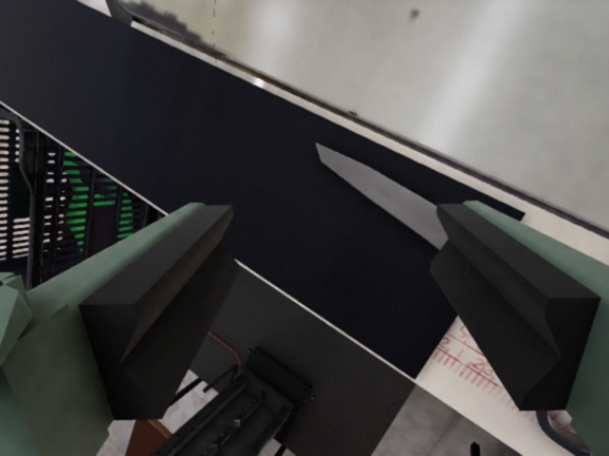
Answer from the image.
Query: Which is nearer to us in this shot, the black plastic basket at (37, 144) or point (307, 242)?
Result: Point (307, 242) is closer to the camera.
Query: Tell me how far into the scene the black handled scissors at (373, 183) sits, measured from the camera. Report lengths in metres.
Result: Somewhere near 0.168 m.
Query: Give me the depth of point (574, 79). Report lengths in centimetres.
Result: About 12.7 cm.
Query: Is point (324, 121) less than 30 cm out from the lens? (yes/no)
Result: Yes
